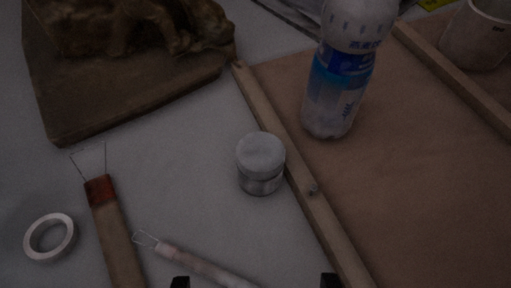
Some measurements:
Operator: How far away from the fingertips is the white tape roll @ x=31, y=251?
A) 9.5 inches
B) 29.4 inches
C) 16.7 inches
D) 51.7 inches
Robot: A
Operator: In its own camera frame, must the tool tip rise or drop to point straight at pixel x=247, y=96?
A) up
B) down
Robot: A
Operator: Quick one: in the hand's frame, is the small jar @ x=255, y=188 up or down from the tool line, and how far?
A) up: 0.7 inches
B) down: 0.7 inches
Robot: B
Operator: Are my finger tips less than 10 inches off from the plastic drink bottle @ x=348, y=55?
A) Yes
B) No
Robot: A
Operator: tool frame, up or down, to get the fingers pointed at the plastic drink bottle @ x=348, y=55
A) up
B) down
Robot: A
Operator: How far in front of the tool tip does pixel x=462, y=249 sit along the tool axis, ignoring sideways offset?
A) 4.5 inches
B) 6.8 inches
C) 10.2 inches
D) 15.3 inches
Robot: A
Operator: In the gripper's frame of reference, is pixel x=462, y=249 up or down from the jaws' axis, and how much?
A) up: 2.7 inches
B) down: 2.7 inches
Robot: B
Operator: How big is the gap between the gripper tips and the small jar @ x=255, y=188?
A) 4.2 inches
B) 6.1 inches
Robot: B
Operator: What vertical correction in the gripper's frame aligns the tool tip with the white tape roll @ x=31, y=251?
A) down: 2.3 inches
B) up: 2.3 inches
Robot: A
